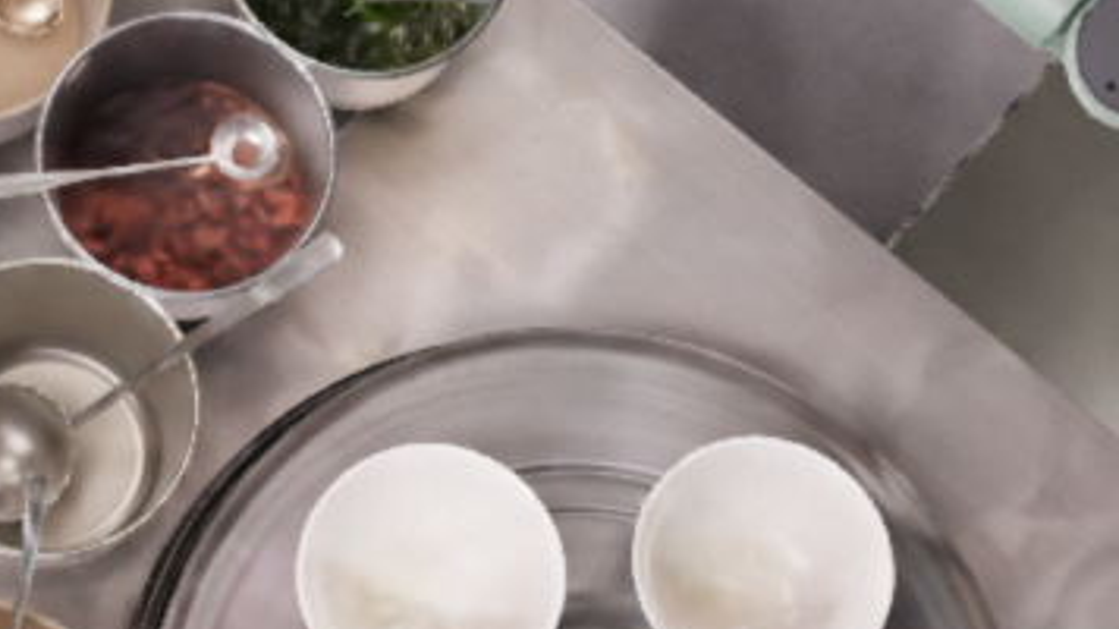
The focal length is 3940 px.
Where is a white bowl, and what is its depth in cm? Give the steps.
Pixel: (375, 573)
Edges: (299, 559), (565, 559)
Size in pixels = 565 − 299 = 266 px
Real size ≈ 11.4 cm
Depth = focal length × real size ÷ size in pixels = 3940 × 11.4 ÷ 266 = 168.9 cm
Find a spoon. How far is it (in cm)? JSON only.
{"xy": [14, 11], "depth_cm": 184.9}
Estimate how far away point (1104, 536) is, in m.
1.806
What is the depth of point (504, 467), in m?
1.714
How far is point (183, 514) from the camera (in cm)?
180.0
